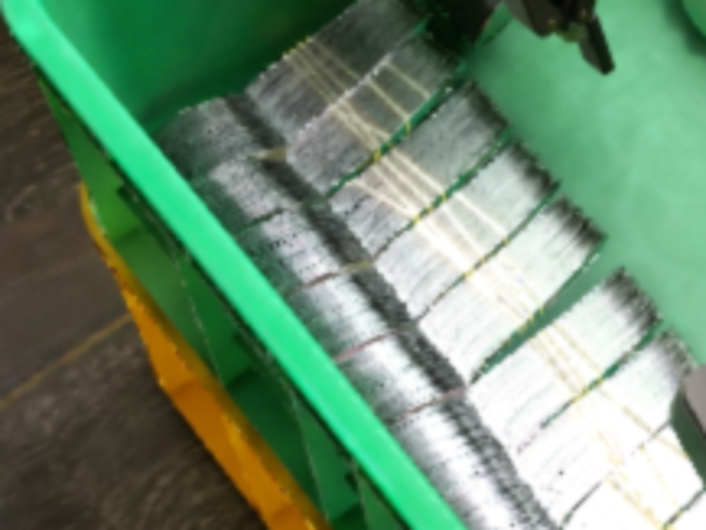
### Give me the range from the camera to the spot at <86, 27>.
about 1.33 m

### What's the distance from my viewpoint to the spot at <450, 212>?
about 1.42 m

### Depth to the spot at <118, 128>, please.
about 1.20 m

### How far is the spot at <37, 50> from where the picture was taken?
about 1.21 m

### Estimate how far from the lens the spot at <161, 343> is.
about 1.60 m

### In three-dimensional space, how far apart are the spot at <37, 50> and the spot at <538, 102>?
about 0.36 m

